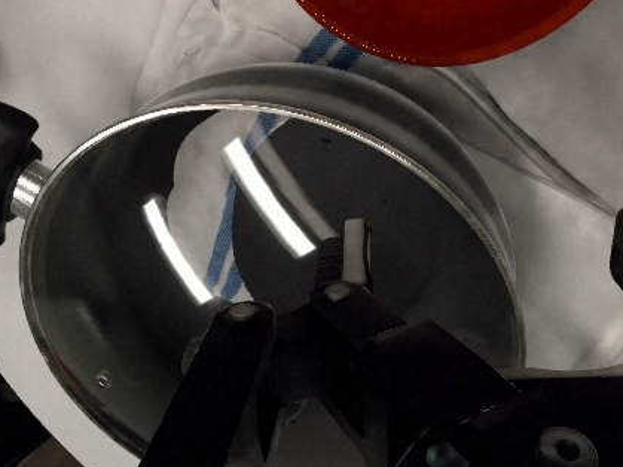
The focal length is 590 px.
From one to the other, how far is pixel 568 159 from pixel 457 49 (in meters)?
0.102

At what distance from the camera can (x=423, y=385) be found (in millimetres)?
84

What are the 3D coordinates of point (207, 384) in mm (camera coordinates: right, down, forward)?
(-16, 24, 96)

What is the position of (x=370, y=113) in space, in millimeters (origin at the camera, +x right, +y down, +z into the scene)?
(26, -51, 247)

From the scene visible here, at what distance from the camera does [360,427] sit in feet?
0.366

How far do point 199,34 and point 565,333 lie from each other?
0.285 m

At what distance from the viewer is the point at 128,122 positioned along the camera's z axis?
0.781ft

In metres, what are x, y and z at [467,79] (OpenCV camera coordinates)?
(0.083, -0.082, 0.305)

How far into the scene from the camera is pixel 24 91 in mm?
373

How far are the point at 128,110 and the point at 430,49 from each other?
198mm

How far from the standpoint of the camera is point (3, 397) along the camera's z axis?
1595mm

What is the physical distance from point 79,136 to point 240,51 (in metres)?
0.131

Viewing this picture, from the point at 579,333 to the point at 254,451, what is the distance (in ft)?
1.065

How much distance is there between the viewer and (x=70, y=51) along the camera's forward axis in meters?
0.352

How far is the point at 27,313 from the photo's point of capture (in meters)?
0.307

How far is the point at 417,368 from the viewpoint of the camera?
8.8 centimetres

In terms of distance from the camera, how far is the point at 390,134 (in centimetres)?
23.5
